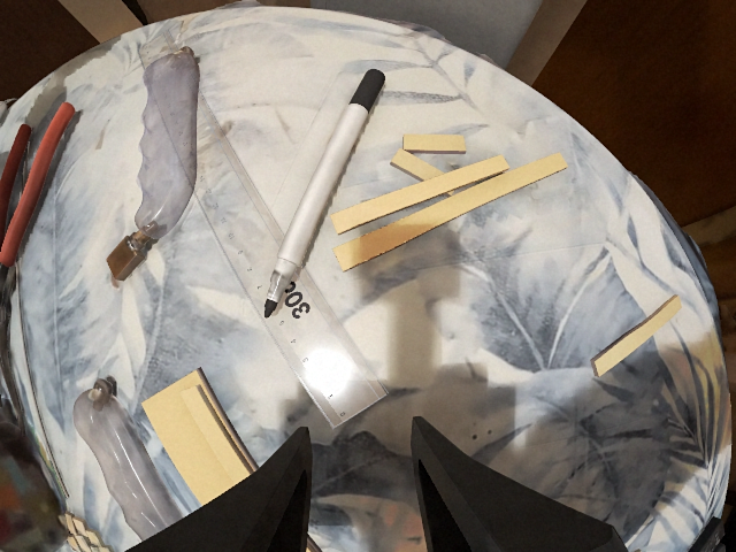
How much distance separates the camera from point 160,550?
0.032 meters

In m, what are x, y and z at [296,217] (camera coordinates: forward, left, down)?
(0.142, 0.032, -0.026)

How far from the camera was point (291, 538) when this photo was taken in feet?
0.234

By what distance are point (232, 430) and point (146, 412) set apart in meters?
0.051

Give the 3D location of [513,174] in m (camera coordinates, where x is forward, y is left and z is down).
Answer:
(0.158, -0.078, -0.054)

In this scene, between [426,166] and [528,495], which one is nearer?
[528,495]

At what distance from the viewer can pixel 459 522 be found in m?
0.051

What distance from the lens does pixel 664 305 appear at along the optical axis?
15.1 cm

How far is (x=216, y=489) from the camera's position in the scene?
12.8cm

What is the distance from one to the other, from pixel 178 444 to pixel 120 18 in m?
1.170

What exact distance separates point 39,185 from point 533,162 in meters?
0.331

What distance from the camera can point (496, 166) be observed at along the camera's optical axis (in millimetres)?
151

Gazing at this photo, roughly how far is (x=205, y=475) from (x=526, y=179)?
228 millimetres

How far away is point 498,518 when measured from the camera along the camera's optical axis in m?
0.041

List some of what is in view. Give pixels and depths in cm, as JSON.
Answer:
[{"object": "translucent glass cutter", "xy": [175, 150], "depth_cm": 14.1}, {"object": "marker pen", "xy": [288, 248], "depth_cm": 13.9}, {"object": "tan strip", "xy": [659, 320], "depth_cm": 14.7}, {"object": "red-handled pliers", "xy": [13, 244], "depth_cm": 13.6}, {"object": "clear ruler", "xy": [220, 201], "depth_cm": 15.4}]

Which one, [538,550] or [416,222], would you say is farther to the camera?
[416,222]

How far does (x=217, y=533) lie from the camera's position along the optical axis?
4.0 cm
